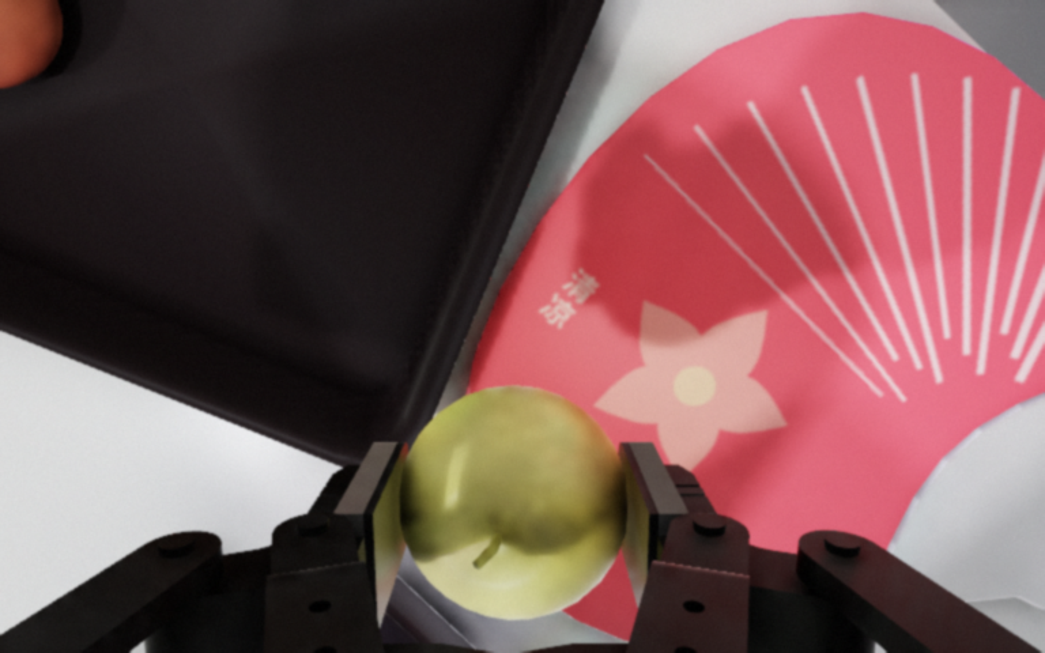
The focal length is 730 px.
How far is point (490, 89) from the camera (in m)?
0.236
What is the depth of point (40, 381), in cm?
26.5
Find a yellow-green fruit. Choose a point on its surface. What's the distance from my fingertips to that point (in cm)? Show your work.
Where the fingertips would meet: at (513, 493), depth ≈ 15.4 cm
Yellow-green fruit: at (520, 546), depth ≈ 13.7 cm
Ahead = object depth - fingertip depth = 13.7 - 15.4 = -1.7 cm
Right of the fingertips ≈ 0.1 cm
Down from the fingertips ≈ 0.6 cm
Straight-line distance = √(ahead² + right² + down²) = √((-1.7)² + 0.1² + 0.6²) = 1.8 cm
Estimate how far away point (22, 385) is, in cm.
26.5
